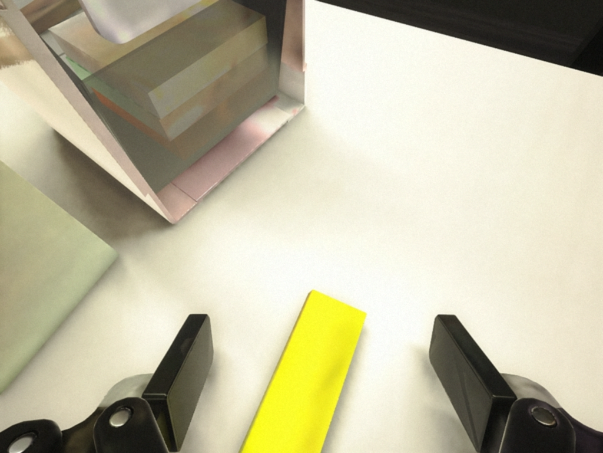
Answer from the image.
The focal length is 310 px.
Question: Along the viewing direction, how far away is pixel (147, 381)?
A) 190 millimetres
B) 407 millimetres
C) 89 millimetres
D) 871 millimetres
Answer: C

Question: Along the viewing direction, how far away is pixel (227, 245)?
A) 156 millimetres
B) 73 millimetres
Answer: A

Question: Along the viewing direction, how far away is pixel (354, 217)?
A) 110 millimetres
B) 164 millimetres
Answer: B

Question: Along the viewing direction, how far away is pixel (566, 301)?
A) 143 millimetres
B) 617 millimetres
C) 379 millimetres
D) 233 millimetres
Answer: A

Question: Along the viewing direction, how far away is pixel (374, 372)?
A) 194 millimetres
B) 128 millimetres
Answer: B

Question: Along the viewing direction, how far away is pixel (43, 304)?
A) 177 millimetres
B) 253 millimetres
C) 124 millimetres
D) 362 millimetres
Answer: C

